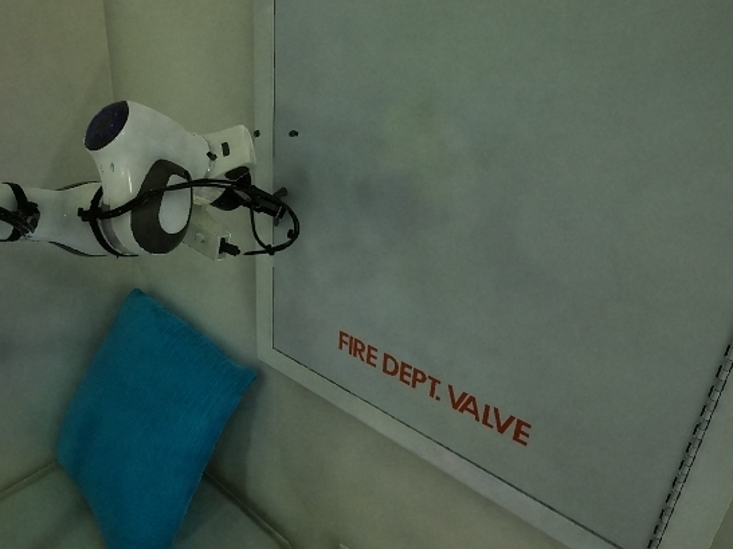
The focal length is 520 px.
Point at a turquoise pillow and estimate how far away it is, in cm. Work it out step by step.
Position in the image: (117, 431)
Edge pixels: (97, 523), (193, 328)
Size in the image = √((193 − 97)² + (523 − 328)²) = 217 px
Physical size ≈ 45.8 cm
Depth = focal length × physical size / size in the image = 520 × 45.8 / 217 = 109.8 cm
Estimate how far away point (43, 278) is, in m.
1.175
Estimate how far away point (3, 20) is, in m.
0.978
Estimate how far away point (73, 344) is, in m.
1.277
